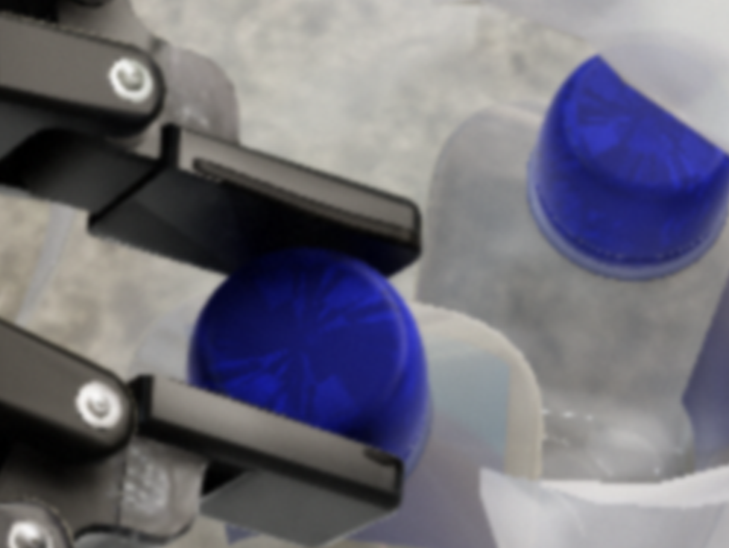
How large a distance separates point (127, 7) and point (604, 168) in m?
0.094

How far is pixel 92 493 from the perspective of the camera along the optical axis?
327 mm

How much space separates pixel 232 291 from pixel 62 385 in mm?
41

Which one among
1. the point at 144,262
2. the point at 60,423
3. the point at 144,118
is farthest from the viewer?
the point at 144,262

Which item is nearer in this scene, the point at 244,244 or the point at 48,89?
the point at 48,89

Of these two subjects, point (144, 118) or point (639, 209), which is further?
point (639, 209)

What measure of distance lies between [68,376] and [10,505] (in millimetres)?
18

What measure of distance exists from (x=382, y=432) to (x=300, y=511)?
14 millimetres

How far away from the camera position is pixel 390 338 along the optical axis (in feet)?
1.169

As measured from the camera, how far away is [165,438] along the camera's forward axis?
334 mm

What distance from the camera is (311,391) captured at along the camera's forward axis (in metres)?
0.353

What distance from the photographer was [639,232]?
1.396 feet

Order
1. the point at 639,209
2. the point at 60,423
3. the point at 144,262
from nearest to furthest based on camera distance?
1. the point at 60,423
2. the point at 639,209
3. the point at 144,262

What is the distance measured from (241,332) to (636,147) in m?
0.090

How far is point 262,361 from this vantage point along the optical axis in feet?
1.166

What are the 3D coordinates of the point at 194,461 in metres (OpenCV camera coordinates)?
(-0.020, 0.022, 0.336)

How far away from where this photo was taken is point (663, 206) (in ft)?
1.380

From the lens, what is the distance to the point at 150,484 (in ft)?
1.088

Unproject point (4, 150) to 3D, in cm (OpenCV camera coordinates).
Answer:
(-4.3, -1.5, 34.5)

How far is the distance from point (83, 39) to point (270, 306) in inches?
1.66

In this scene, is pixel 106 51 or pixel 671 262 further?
pixel 671 262

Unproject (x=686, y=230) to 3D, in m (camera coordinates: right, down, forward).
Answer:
(0.048, -0.007, 0.427)

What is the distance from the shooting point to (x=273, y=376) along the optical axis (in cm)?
35.4
